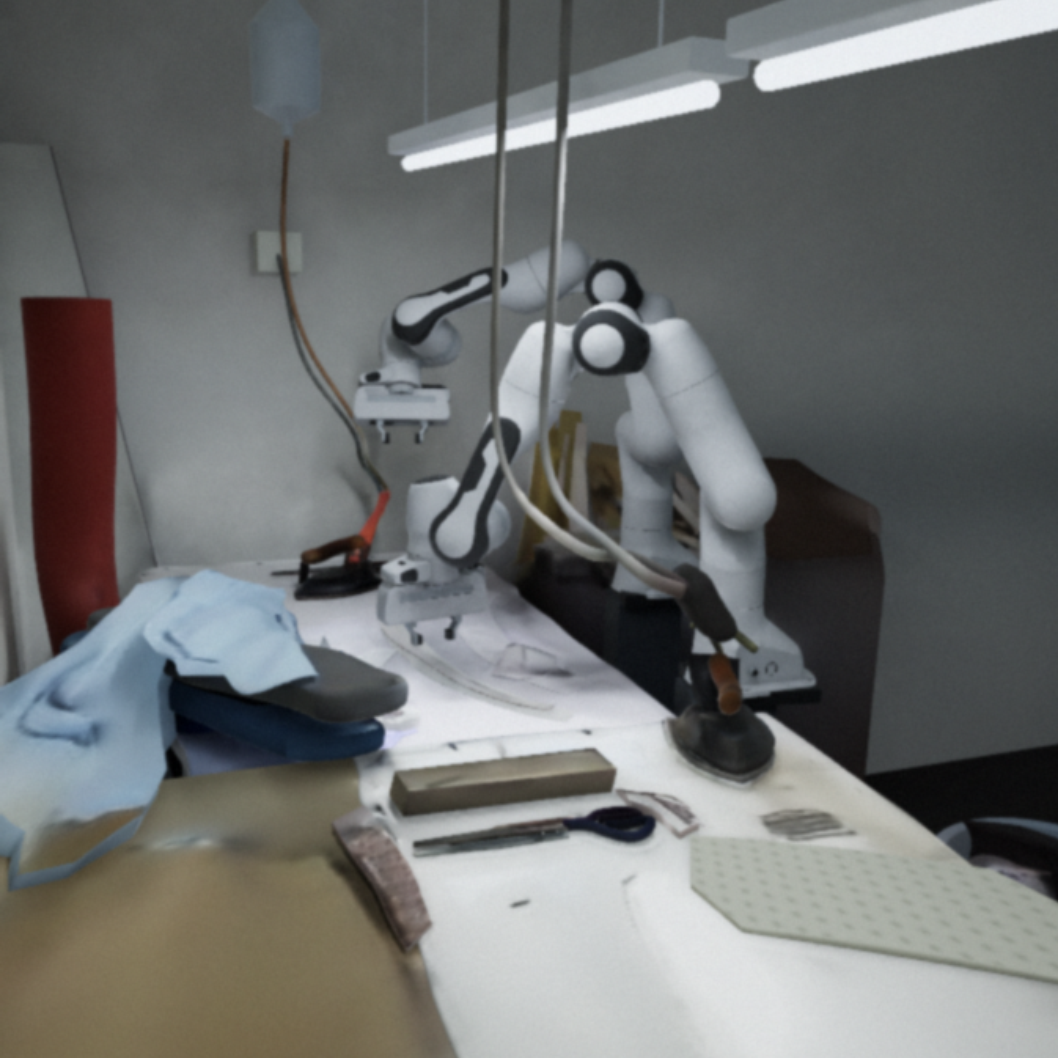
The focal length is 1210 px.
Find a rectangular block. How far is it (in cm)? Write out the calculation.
Location: (527, 778)
Edges: (390, 795), (616, 768)
Span in the image = √((616 − 390)² + (795 − 768)²) = 228 px
Real span ≈ 28.2 cm
Depth = focal length × real span ÷ span in the image = 1210 × 28.2 ÷ 228 = 149.7 cm
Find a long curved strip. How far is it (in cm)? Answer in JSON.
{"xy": [565, 712], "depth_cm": 194.6}
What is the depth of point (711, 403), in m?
1.92
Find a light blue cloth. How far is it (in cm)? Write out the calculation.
Location: (211, 634)
Edges: (154, 613), (301, 651)
Span in the image = √((301 − 154)² + (651 − 613)²) = 152 px
Real span ≈ 22.4 cm
Depth = focal length × real span ÷ span in the image = 1210 × 22.4 ÷ 152 = 178.3 cm
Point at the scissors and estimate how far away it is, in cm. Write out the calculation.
Location: (612, 819)
Edges: (440, 837), (655, 822)
Span in the image = √((655 − 440)² + (837 − 822)²) = 216 px
Real span ≈ 25.3 cm
Depth = focal length × real span ÷ span in the image = 1210 × 25.3 ÷ 216 = 141.7 cm
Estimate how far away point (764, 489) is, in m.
1.89
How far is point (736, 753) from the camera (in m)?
1.58
